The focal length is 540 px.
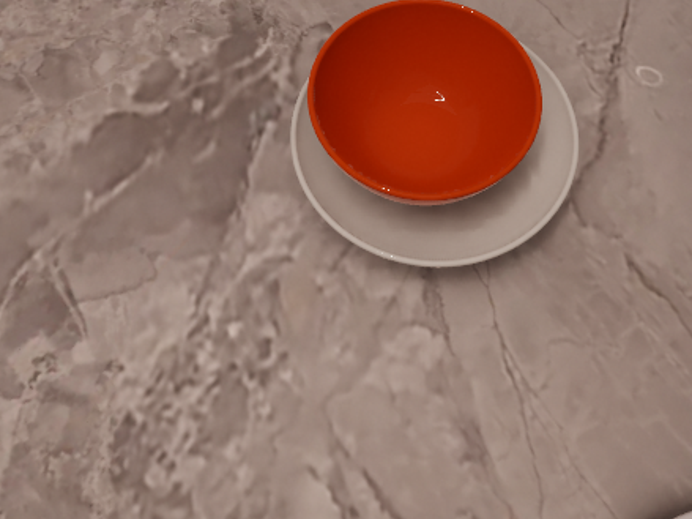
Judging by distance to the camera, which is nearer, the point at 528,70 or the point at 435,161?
the point at 528,70

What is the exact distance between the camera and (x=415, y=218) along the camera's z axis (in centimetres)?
28.9

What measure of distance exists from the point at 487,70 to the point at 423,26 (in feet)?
0.14

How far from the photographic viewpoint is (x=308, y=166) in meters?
0.29

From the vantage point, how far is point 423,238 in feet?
0.92

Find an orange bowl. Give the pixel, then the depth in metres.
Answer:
(416, 98), 0.306 metres

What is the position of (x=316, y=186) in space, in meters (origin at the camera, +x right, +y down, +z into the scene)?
(-0.015, -0.038, 0.282)

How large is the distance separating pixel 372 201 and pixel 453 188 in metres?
0.04

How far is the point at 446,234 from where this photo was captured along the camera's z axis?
28.1 cm

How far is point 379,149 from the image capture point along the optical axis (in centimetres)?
29.8

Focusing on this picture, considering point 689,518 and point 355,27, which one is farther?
point 355,27

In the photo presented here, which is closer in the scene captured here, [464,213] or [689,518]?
[689,518]

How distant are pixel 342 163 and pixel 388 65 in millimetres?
87

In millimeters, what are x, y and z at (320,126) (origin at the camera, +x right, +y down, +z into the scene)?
(-11, -64, 256)

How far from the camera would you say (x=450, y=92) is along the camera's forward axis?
0.30 metres

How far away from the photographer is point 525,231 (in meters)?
0.26

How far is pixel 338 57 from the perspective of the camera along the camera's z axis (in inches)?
10.90
